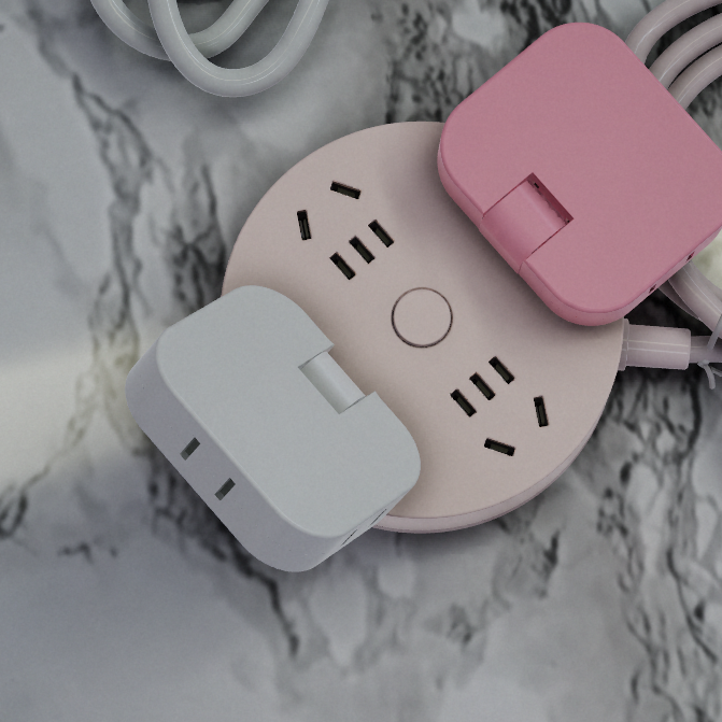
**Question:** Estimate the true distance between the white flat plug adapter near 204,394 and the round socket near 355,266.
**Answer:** 6.9 centimetres.

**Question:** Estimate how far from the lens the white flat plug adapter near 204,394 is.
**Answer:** 87.1 centimetres.

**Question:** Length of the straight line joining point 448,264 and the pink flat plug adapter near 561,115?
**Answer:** 4.7 centimetres.

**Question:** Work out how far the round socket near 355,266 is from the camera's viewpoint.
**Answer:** 92.2 centimetres.

